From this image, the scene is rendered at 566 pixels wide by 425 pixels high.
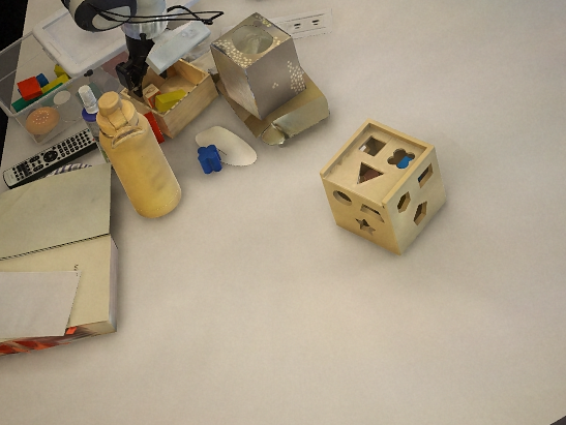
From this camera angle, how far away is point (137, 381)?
1.966m

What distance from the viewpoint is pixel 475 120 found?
213.9 centimetres

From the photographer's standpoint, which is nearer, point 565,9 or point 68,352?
point 68,352

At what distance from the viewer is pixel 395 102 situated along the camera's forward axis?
2.215 metres

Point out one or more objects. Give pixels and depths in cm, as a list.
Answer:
- tissue box (242, 66): 210.6 cm
- cream open book (80, 195): 220.6 cm
- water bottle (141, 179): 210.0 cm
- wooden shape sorter cube (392, 237): 195.5 cm

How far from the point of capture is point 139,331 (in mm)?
2029

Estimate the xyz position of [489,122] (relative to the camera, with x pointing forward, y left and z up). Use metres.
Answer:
(2.128, -0.371, 0.161)

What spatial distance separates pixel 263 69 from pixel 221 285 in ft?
1.307

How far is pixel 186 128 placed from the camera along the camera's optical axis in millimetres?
2310

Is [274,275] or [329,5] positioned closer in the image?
[274,275]

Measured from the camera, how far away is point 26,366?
204.2 centimetres

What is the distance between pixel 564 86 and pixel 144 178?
0.772 m

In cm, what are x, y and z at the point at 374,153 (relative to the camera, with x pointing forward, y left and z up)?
(205.5, -15.8, 10.2)

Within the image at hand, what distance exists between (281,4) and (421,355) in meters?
0.923

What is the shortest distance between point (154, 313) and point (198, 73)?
1.745 ft

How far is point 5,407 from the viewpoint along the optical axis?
6.555 ft

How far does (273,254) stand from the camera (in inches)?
81.13

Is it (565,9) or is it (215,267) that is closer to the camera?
(215,267)
